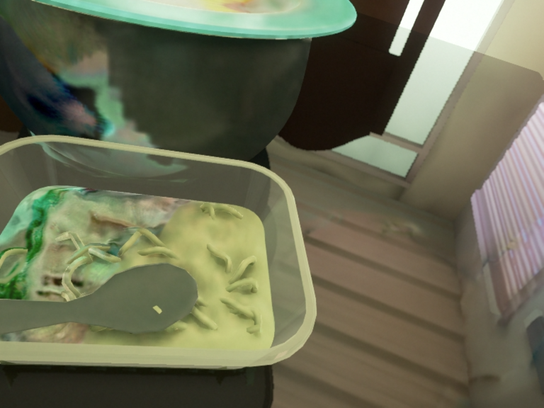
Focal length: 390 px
Query: Can you tell how far the clear food container at [205, 172] is from the camera? Use cm. Reply in plain English.
Result: From where the picture was taken, the clear food container at [205, 172] is about 21.4 centimeters away.
Query: Can you tell how far the spot at pixel [113, 89] is from the camera? Use cm. Reply in plain English.
Result: From where the picture was taken, the spot at pixel [113, 89] is about 18.6 centimeters away.
Query: Can you tell how far the serving spoon at [133, 289] is from the camera? Use cm. Reply in plain English.
Result: From where the picture was taken, the serving spoon at [133, 289] is about 15.7 centimeters away.
